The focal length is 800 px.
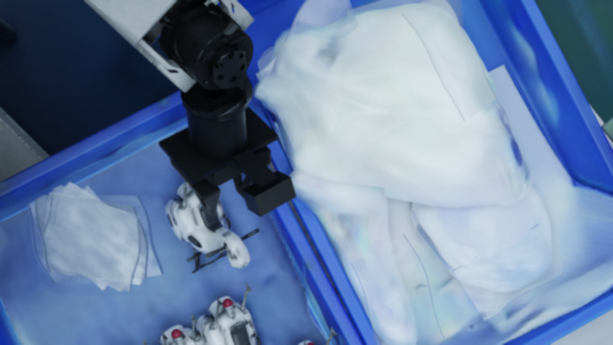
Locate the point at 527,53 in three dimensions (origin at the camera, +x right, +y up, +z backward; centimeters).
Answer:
(28.4, 15.3, -102.8)

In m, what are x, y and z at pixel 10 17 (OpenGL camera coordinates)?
(-0.613, 0.322, -1.661)

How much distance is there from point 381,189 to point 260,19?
28.0 centimetres

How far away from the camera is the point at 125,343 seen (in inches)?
38.86

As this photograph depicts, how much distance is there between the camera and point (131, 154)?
1.011 metres

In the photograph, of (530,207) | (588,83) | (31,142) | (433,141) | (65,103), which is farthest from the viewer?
(65,103)

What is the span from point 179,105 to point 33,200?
221 mm

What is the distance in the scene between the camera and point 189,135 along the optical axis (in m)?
0.799

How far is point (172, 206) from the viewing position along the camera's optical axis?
0.958 m

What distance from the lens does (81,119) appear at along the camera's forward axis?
165.5 centimetres

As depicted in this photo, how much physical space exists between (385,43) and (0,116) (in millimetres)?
817

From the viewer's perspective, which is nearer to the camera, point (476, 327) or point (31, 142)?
point (476, 327)

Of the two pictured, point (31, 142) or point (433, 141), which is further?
point (31, 142)

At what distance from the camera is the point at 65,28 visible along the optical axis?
5.479 ft

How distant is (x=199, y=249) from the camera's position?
3.145 feet

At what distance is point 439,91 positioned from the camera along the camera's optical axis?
0.882 metres

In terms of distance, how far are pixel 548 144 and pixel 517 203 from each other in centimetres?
12.2
